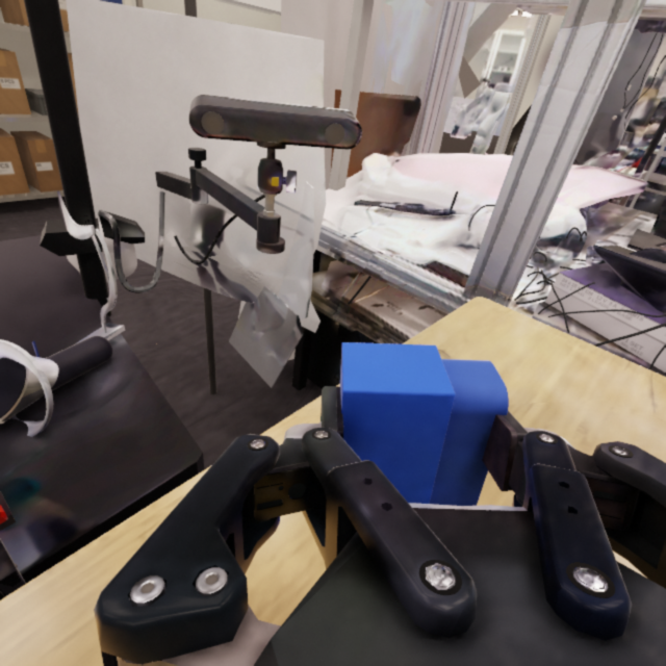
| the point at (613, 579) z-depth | 2.6 in |
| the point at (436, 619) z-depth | 2.4 in |
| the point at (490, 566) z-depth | 3.0 in |
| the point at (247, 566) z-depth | 4.0 in |
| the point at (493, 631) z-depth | 2.5 in |
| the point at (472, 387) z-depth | 5.5 in |
